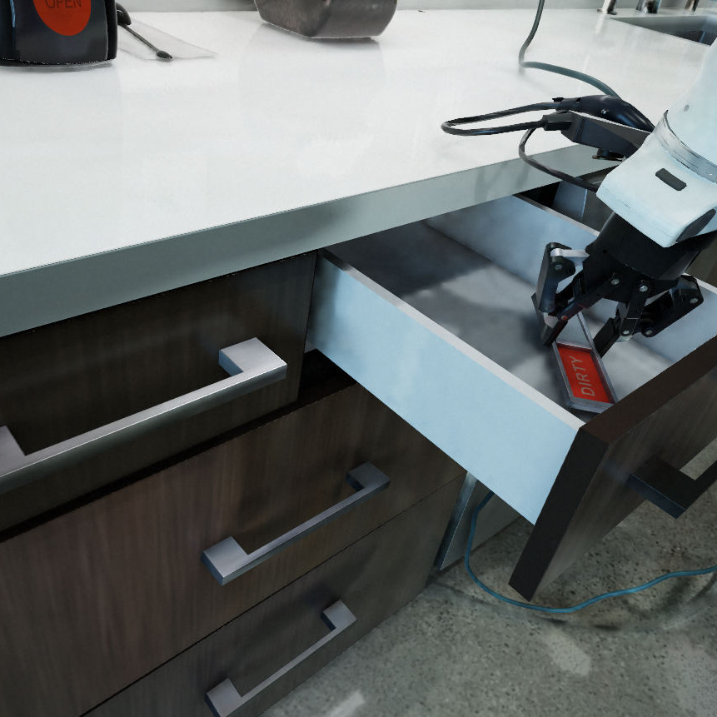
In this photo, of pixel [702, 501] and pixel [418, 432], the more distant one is pixel [702, 501].
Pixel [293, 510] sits 70.2 cm from the camera.
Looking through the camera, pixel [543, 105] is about 60.8 cm away.
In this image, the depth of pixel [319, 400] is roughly 62.2 cm.
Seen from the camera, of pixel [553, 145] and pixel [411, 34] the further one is pixel [411, 34].
